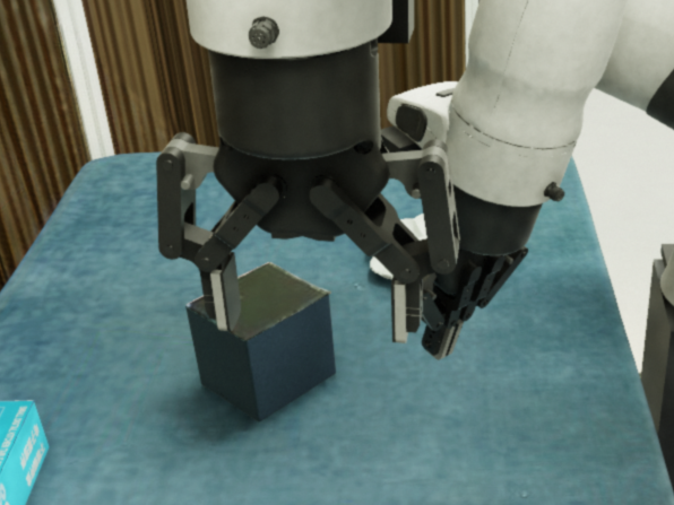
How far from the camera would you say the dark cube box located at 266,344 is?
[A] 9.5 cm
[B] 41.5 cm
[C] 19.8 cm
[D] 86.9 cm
[D] 86.9 cm
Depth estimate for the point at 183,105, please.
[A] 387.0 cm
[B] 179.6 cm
[B] 179.6 cm
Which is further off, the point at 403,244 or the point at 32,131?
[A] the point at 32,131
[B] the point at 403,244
[A] the point at 32,131
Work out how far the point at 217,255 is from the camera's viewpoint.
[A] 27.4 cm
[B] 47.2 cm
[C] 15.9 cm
[B] 47.2 cm
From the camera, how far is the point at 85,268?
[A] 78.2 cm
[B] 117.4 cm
[B] 117.4 cm
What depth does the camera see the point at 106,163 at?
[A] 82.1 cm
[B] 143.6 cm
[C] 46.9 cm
[B] 143.6 cm
